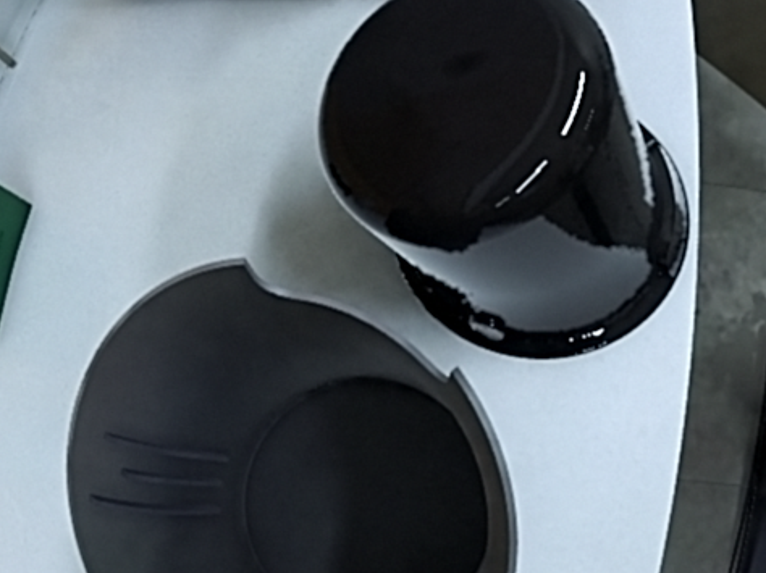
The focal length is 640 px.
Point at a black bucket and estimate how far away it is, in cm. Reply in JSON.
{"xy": [543, 238], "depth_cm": 23.8}
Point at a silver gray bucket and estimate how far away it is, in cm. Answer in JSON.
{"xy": [204, 441], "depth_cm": 29.4}
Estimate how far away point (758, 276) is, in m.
1.101
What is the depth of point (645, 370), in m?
0.318
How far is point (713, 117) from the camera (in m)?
1.236
